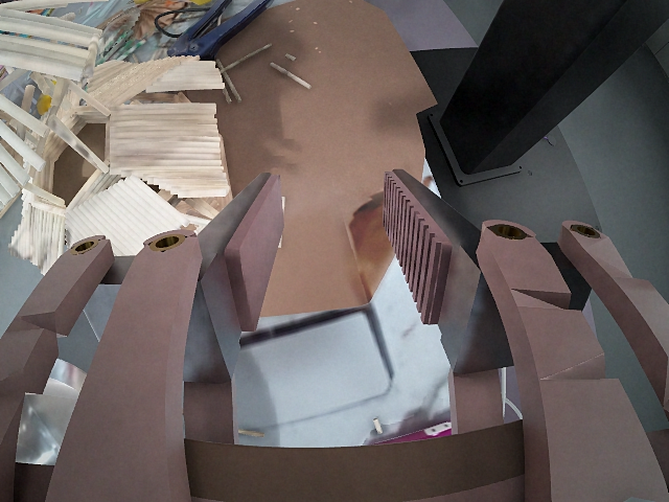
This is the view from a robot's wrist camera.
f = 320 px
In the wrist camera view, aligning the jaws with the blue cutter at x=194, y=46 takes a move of seventeen centimetres to the left and twelve centimetres up.
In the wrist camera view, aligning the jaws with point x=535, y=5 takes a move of twenty-four centimetres to the right and eighteen centimetres up.
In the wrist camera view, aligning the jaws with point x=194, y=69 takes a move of ten centimetres to the left and six centimetres up.
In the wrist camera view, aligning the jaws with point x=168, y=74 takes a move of eleven centimetres to the left and six centimetres up.
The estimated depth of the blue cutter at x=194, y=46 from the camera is thirty-two centimetres.
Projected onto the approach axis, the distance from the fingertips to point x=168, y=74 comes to twelve centimetres.
